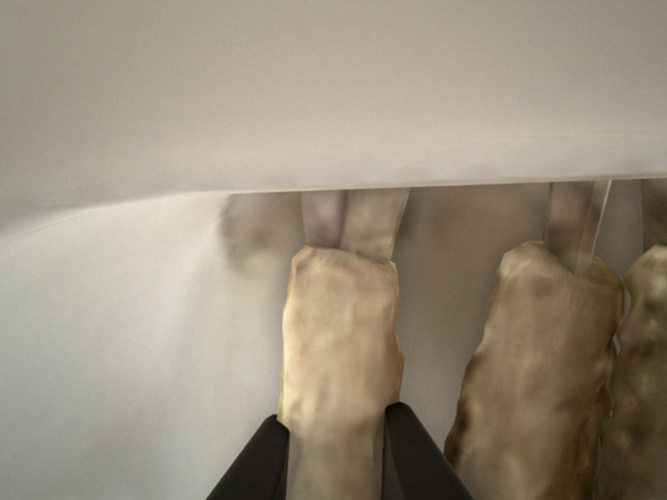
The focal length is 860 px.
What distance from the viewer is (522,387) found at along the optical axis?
0.319 feet

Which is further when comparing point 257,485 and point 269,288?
point 269,288

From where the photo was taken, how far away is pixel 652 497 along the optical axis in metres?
0.093

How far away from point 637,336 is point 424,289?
0.030 meters

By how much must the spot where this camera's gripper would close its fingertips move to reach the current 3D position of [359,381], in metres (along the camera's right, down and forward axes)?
(0.003, -0.010, -0.013)

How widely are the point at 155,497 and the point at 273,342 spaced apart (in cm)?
2.6

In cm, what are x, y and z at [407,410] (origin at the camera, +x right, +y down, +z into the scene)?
(0.9, 2.0, 10.5)

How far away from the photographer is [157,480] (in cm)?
11.5

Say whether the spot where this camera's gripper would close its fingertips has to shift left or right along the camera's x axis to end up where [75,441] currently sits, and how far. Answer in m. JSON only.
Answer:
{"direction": "left", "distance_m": 0.029}

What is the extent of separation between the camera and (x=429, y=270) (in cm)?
11.4

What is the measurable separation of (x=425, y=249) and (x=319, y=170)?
0.077 meters

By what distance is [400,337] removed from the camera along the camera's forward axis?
11.8cm

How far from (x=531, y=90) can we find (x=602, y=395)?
7.3 cm

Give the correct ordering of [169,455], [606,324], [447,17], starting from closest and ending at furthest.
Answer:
[447,17], [606,324], [169,455]

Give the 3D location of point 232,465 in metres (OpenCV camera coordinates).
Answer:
(-0.011, 0.023, 0.094)

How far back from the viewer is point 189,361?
0.119 metres

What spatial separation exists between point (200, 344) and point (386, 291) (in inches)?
1.26

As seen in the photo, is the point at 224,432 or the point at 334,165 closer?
the point at 334,165

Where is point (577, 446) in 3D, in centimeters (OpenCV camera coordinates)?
(2.8, 2.3, 10.0)

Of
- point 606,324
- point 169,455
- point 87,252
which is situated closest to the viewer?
point 87,252

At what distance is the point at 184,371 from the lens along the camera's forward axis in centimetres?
11.9

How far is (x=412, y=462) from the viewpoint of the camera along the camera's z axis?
3.53 inches

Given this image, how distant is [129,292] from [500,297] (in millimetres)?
42

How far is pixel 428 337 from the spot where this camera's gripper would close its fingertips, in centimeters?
1.9

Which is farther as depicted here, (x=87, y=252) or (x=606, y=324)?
(x=606, y=324)

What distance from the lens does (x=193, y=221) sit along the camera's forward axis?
0.096m
